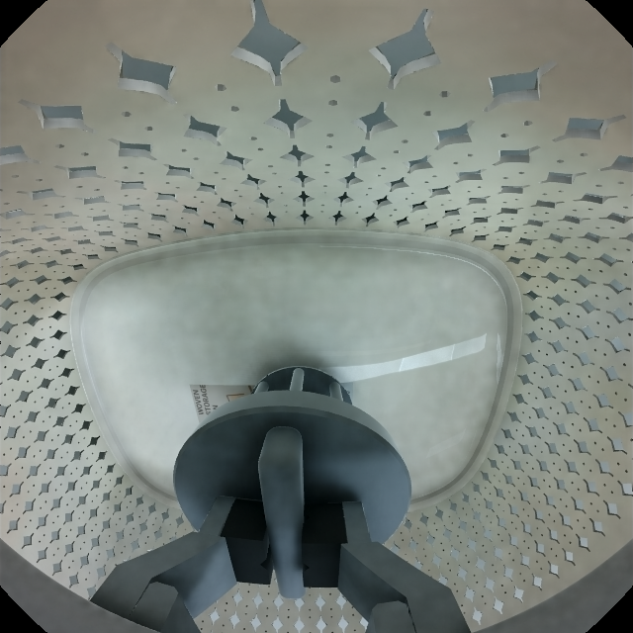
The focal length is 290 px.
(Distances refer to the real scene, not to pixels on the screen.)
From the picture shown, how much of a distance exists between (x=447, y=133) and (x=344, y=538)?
0.153 metres

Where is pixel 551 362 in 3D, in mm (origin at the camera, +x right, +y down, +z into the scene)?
(113, 22, 104)

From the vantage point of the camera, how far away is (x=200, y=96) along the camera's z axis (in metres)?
0.024

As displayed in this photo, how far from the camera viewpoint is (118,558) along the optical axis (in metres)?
0.103

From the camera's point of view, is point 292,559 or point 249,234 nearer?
point 292,559

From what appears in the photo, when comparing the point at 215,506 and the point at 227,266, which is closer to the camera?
the point at 215,506

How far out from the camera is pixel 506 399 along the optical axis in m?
0.135

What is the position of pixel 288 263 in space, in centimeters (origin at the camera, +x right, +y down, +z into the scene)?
(-1.2, -2.2, 11.9)

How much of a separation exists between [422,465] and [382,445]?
4.71 inches

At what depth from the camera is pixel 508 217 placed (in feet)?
0.245

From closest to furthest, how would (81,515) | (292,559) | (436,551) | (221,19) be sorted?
(221,19) < (292,559) < (81,515) < (436,551)

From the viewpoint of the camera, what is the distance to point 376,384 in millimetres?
131

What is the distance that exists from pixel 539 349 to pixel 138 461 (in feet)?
0.818

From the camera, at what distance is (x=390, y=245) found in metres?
0.117

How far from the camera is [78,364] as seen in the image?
4.85 inches

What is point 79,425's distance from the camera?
12.0 cm

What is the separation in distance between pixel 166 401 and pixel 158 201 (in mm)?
106
